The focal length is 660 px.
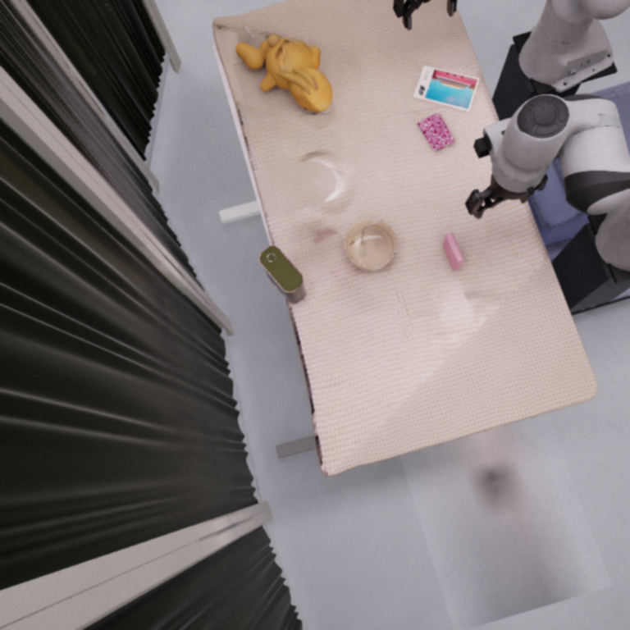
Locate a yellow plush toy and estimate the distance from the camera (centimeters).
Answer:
[311, 92], 157.3 centimeters

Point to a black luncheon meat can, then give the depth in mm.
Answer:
[271,258], 1460 mm

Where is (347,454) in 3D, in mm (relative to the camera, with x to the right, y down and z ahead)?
(71, 305, 1458)

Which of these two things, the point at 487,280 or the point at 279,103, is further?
the point at 279,103

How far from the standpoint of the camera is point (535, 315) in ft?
4.924

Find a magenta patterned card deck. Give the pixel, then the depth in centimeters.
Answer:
(434, 131), 161.5 centimeters

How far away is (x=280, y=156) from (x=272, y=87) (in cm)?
19.2

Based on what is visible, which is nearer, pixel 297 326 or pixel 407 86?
pixel 297 326

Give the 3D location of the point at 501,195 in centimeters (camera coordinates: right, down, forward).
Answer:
(32.9, -21.0, 117.1)

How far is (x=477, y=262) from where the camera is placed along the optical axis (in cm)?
153.8

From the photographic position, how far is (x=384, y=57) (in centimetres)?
167.9

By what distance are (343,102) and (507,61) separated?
449 mm

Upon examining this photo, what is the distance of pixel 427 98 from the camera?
1.641 m

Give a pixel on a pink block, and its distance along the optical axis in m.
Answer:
(449, 246), 1.489 m

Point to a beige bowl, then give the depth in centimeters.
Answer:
(366, 242), 156.1 centimeters

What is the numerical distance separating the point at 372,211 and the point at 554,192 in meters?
0.524

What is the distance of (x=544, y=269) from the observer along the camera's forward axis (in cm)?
152.4

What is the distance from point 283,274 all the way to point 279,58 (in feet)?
1.785

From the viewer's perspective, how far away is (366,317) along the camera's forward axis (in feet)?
5.009

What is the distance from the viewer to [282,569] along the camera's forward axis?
1.978 metres

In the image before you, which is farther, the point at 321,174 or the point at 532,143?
the point at 321,174

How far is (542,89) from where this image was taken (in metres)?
1.620
